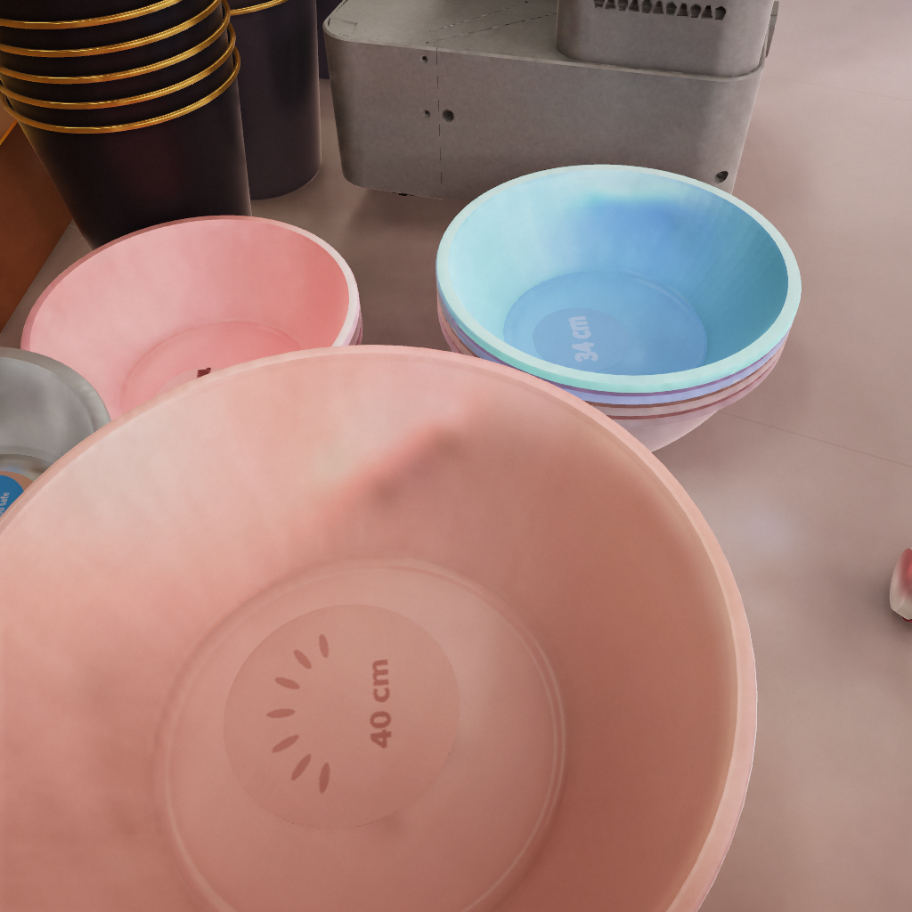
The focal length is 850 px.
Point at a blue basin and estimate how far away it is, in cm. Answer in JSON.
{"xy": [672, 275], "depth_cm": 92.3}
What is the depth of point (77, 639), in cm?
48.4
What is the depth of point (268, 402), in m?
0.540
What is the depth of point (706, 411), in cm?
74.1
